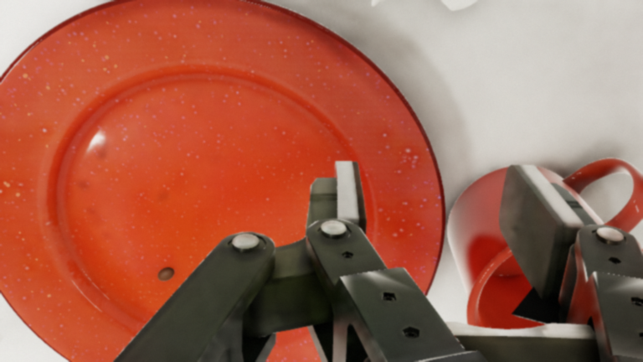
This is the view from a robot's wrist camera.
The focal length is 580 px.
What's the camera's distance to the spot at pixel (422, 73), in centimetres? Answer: Approximately 31.4 cm.
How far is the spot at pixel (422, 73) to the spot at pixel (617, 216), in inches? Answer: Approximately 4.8 in.
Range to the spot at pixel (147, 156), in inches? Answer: Approximately 12.5 in.
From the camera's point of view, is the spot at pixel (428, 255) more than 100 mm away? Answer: Yes.
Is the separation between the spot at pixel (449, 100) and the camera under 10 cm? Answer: No.
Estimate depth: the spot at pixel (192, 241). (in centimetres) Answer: Approximately 34.2 cm.
